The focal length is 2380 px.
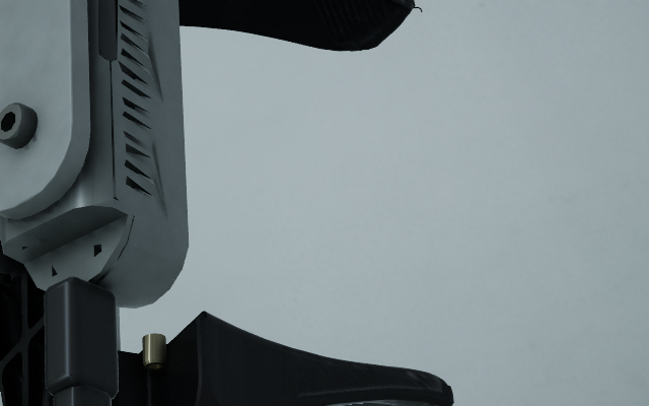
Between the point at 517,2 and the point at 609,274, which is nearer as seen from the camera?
the point at 609,274

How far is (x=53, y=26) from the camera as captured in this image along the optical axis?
1.269ft

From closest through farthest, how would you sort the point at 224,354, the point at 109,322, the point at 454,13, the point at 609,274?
the point at 109,322 < the point at 224,354 < the point at 609,274 < the point at 454,13

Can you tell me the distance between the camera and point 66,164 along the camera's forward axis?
1.230ft

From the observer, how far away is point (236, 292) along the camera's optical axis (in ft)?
2.339

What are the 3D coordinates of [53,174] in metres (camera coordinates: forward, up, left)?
(0.375, 0.005, 0.043)

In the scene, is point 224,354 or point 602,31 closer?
point 224,354

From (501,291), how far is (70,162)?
34.7cm

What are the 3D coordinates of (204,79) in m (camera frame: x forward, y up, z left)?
(0.751, 0.039, 0.038)

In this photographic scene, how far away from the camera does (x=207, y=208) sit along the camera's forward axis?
72.8cm

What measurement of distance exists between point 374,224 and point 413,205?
0.044ft

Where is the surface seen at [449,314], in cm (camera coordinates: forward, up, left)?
(70.5, -3.3, -3.7)

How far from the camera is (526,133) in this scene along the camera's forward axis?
73.5 cm

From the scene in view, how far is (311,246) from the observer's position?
2.360ft

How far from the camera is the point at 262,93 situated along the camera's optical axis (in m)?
0.747

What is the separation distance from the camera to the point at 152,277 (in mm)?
388

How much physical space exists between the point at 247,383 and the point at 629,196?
11.37 inches

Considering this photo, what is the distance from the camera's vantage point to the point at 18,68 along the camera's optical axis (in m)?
0.389

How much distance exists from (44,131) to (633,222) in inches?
14.37

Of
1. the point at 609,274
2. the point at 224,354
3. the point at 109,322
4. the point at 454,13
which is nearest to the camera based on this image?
the point at 109,322

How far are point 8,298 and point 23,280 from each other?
0.063 ft

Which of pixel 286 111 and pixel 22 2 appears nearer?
pixel 22 2

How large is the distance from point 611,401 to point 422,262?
0.072 meters
